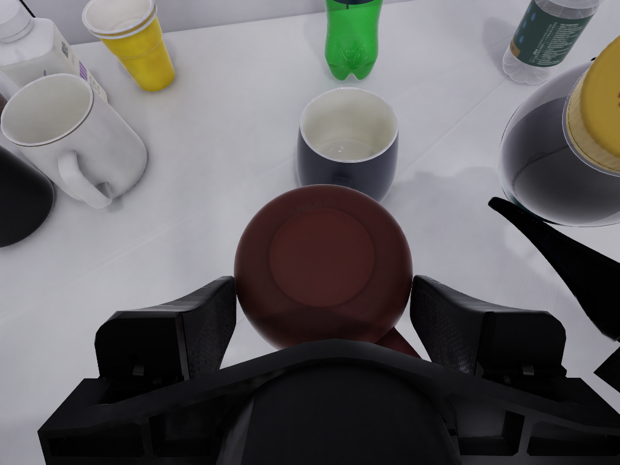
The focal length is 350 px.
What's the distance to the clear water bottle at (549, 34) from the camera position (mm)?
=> 346 millimetres
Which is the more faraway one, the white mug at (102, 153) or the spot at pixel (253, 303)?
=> the white mug at (102, 153)
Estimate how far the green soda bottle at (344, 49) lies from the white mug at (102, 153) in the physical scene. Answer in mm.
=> 263 millimetres
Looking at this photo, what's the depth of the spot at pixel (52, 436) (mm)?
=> 86 millimetres
